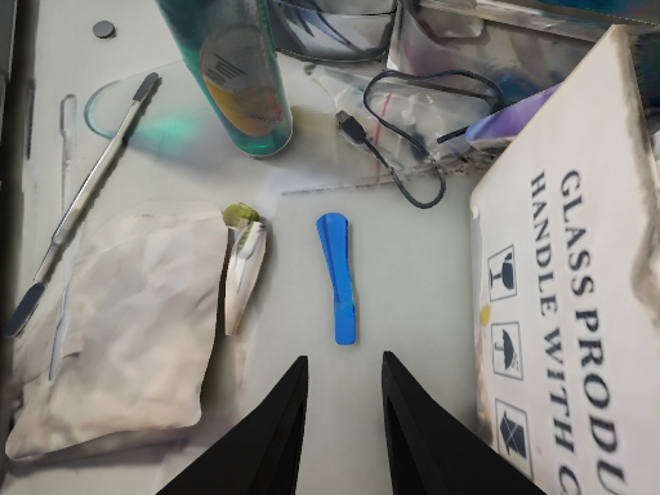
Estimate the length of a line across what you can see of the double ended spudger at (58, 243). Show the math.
Physical size ~ 16.8 cm
Edges: (9, 337), (150, 73)
Size in the image = sqrt((150 - 9)**2 + (337 - 73)**2) = 299 px
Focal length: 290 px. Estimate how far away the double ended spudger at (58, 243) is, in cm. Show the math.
Distance = focal length * physical size / size in the image = 290 * 16.8 / 299 = 16.3 cm
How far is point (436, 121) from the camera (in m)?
0.181
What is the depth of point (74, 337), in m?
0.143
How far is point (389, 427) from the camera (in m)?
0.092
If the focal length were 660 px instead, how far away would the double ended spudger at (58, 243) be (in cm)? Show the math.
Distance = focal length * physical size / size in the image = 660 * 16.8 / 299 = 37.1 cm
